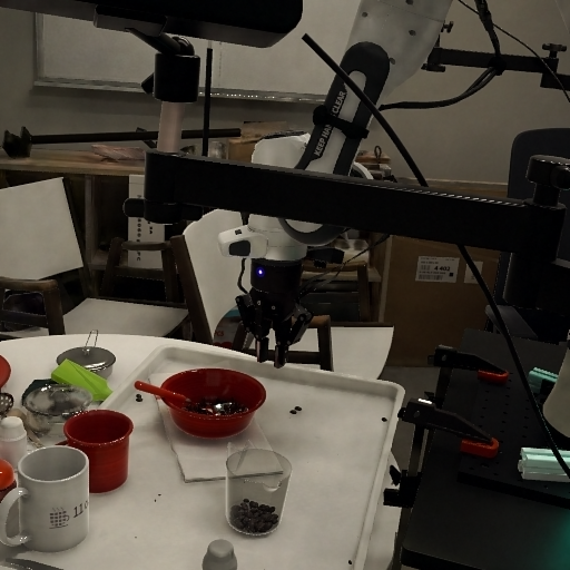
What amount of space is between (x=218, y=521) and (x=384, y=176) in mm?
1954

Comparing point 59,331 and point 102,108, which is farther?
point 102,108

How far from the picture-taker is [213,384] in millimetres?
1312

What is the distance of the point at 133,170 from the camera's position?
8.725 feet

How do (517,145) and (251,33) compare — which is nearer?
(251,33)

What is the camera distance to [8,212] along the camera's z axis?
2486 millimetres

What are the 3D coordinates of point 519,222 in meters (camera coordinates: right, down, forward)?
(0.122, -0.033, 0.420)

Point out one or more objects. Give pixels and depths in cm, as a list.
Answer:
- clear measuring cup (246, 477): 105.1 cm
- white mug (40, 501): 92.3 cm

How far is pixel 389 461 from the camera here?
3.972ft

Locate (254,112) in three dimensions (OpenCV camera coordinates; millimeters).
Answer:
(-113, -633, 2966)

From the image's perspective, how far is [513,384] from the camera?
107.0 cm

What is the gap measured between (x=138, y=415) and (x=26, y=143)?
1.680 m

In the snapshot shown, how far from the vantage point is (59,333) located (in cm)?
214.6

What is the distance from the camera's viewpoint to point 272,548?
3.237 feet

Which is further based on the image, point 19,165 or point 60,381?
point 19,165

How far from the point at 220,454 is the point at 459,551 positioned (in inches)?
19.71

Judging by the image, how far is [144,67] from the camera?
2866 millimetres
